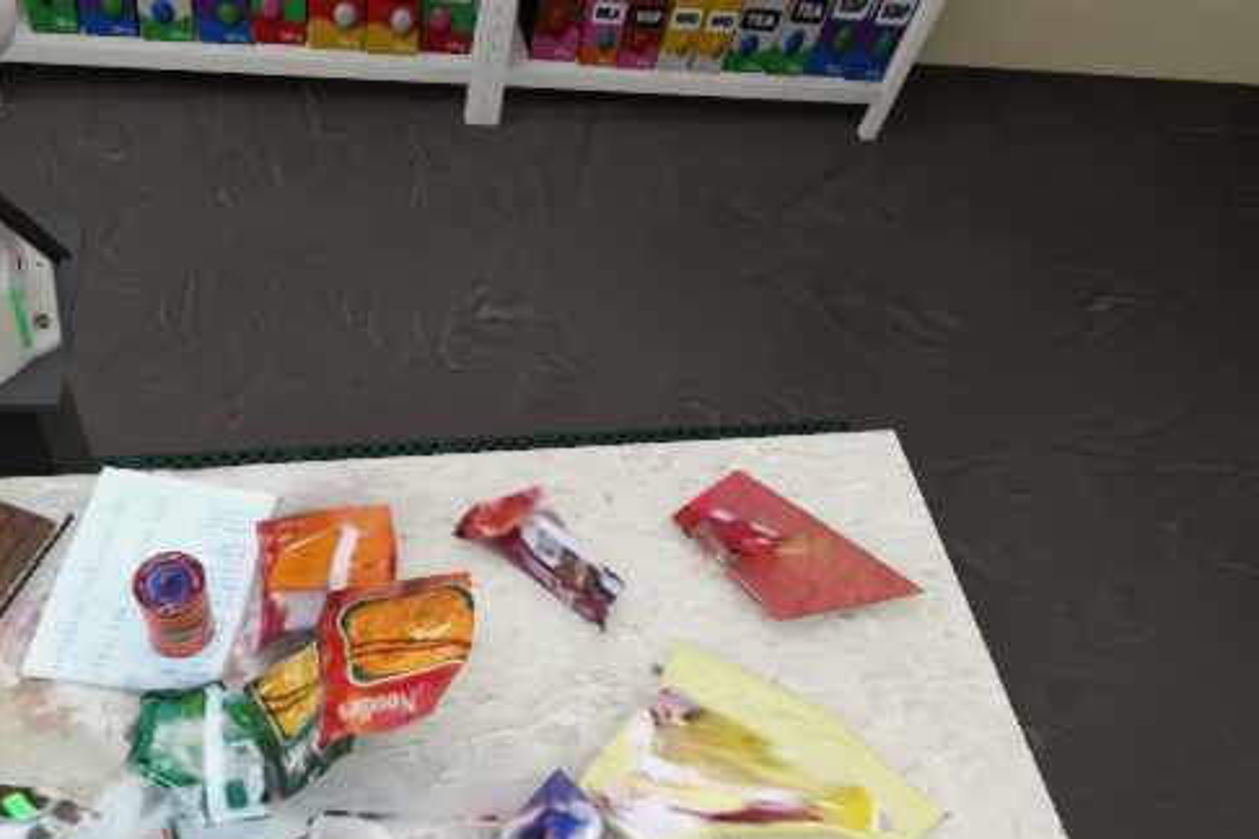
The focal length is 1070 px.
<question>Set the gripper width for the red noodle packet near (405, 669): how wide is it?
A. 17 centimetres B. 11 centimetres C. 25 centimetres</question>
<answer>B</answer>
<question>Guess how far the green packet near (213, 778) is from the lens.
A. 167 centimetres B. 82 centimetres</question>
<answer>B</answer>
